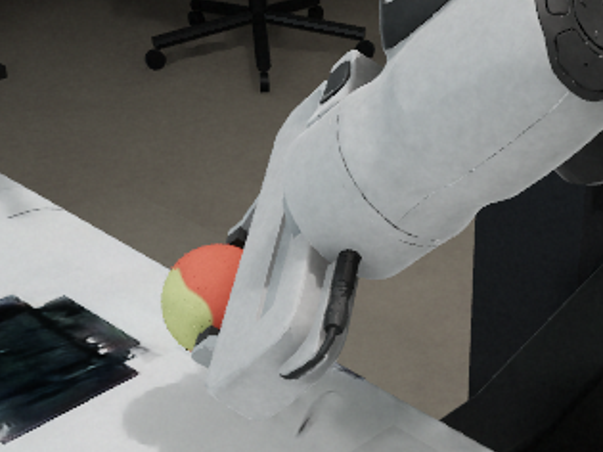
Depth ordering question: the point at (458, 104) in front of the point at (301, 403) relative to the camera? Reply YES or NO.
YES
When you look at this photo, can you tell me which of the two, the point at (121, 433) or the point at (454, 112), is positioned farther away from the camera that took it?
point at (121, 433)
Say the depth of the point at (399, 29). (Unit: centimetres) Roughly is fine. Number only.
59
